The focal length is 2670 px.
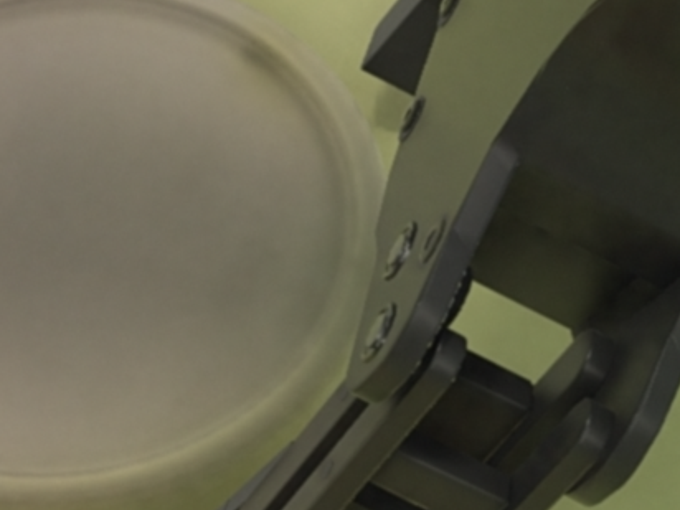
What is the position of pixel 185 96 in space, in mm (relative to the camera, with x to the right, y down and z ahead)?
(-19, -20, 330)

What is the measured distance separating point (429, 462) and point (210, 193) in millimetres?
85

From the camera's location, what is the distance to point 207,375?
30.8cm

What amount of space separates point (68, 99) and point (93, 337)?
0.116 ft

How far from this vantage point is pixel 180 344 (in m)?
0.310

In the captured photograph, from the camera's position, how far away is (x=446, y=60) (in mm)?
264

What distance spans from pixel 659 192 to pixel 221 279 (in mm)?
92

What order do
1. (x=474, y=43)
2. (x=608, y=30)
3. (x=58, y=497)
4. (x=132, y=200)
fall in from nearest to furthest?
1. (x=608, y=30)
2. (x=474, y=43)
3. (x=58, y=497)
4. (x=132, y=200)

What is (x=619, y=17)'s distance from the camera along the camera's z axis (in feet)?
0.729

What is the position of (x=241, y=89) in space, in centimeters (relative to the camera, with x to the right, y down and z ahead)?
(-1.2, -2.0, 33.1)

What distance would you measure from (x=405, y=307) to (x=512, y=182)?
0.015 metres

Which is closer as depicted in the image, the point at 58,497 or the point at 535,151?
the point at 535,151

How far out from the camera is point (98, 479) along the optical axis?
29.8 centimetres

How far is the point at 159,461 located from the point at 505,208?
0.245 feet

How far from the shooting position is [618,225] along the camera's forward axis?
0.776ft

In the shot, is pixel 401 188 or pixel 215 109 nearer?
pixel 401 188

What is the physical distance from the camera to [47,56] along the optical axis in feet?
1.097

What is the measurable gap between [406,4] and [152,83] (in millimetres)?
33

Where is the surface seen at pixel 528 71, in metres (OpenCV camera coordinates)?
(0.016, -0.016, 0.231)

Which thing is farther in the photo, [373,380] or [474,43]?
[474,43]

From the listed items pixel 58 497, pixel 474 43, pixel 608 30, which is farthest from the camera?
pixel 58 497

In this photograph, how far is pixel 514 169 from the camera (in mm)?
232

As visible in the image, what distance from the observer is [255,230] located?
0.319 metres
